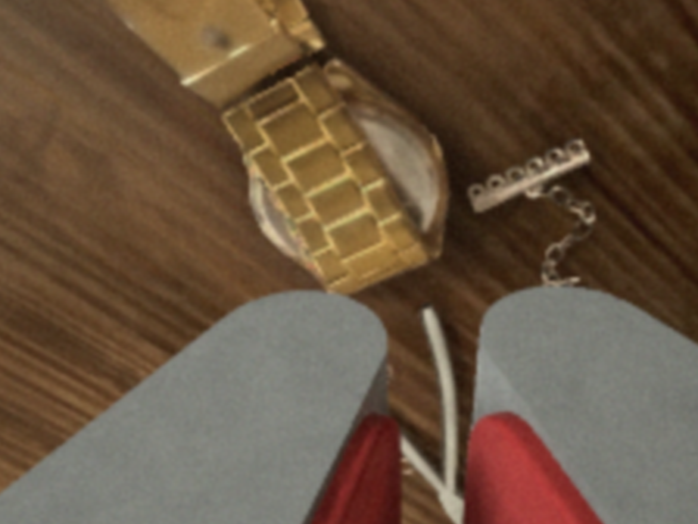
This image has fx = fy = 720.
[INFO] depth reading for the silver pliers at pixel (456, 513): 21.5 centimeters
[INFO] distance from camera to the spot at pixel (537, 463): 6.2 centimeters
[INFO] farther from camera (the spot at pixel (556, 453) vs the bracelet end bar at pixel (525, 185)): the bracelet end bar at pixel (525, 185)
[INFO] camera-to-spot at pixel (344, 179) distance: 14.6 centimeters
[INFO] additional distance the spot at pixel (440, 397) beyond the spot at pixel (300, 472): 13.0 centimeters
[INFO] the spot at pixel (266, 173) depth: 14.6 centimeters
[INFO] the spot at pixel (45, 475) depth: 6.1 centimeters
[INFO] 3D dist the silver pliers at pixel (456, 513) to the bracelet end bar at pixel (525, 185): 10.9 centimeters
